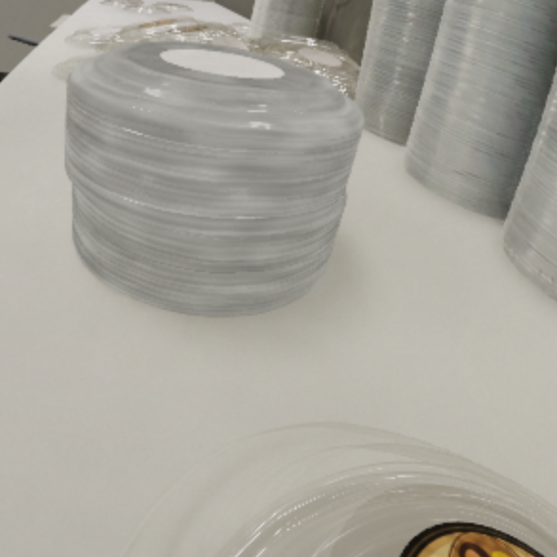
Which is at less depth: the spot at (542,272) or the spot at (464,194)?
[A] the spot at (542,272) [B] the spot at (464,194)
A

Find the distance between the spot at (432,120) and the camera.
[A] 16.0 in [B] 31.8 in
A

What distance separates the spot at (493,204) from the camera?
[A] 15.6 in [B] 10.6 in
A

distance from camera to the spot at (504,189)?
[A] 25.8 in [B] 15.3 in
B

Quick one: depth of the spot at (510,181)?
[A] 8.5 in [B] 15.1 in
B

